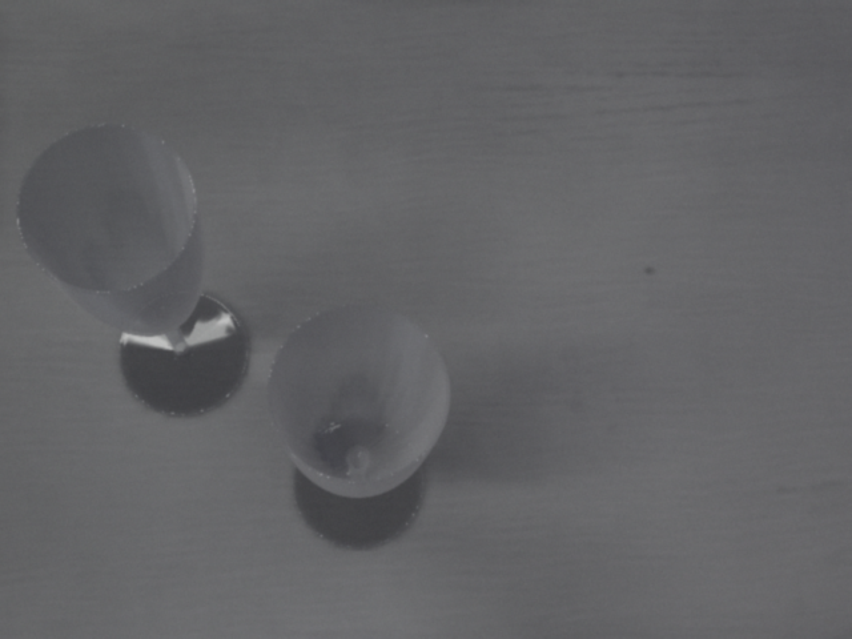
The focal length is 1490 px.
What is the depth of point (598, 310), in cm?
66.3
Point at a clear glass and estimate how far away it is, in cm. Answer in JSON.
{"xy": [140, 253], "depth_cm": 55.1}
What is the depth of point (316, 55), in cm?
68.5
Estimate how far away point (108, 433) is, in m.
0.640
